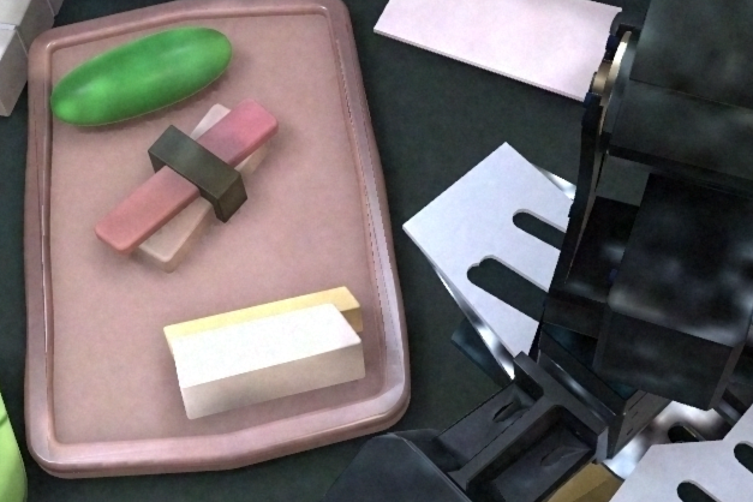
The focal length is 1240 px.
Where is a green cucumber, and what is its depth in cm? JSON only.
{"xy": [183, 70], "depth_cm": 54.6}
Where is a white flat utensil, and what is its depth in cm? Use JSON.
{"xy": [478, 29], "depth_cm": 57.3}
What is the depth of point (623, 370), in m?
0.29
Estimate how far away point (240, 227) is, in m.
0.53
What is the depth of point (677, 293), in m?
0.27
